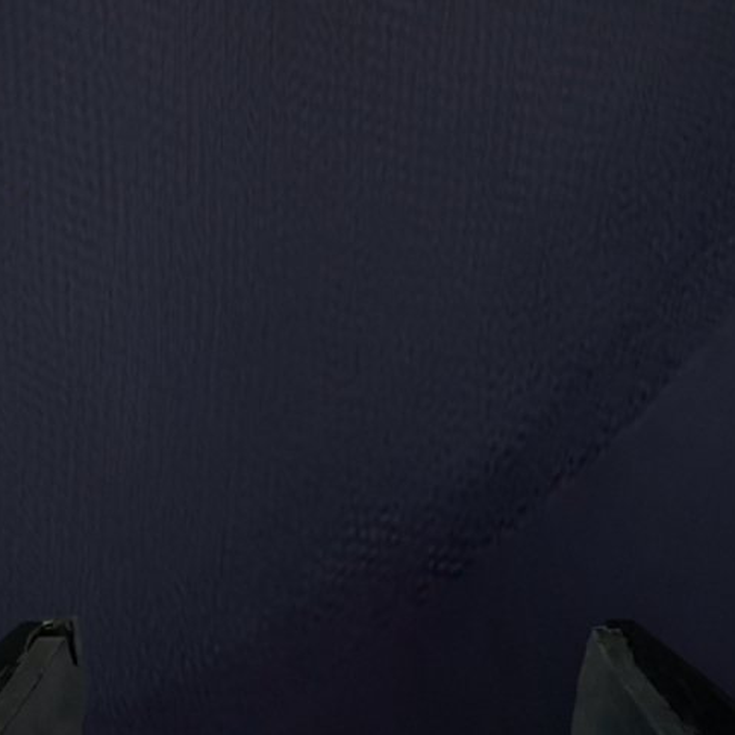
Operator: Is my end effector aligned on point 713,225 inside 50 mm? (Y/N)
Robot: N
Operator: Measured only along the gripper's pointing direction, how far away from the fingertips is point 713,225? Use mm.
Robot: About 123 mm, forward only.
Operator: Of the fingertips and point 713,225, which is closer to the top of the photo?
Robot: Point 713,225 is closer to the top edge than the fingertips.
